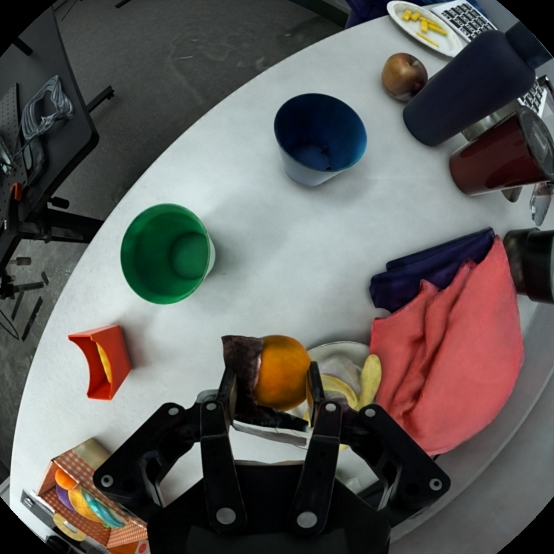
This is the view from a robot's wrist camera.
TCP vertical move in camera frame for the pink folded cloth at column 424, row 369	down
the blue cup at column 339, row 136 forward offset from the gripper tips along the tool axis	4.5in
finger alignment to the blue cup at column 339, row 136	2.6in to the right, 6.9in up
